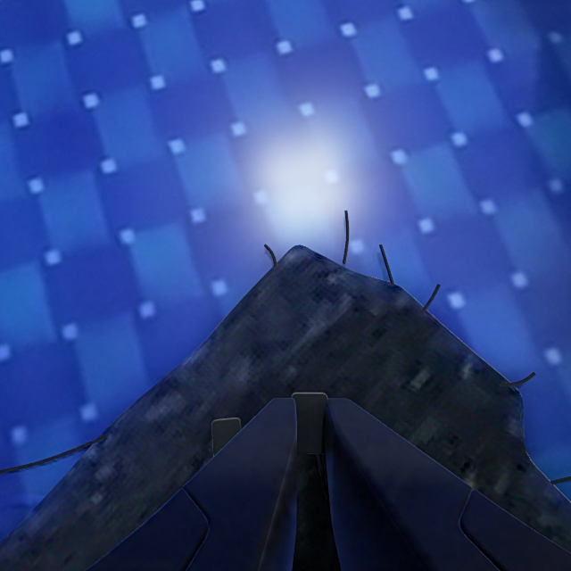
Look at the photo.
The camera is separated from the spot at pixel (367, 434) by 6.3 cm.
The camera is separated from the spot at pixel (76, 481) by 12.2 cm.
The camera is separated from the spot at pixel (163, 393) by 12.4 cm.
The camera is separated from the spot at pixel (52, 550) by 11.7 cm.
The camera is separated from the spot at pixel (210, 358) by 12.5 cm.
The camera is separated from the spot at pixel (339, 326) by 12.3 cm.
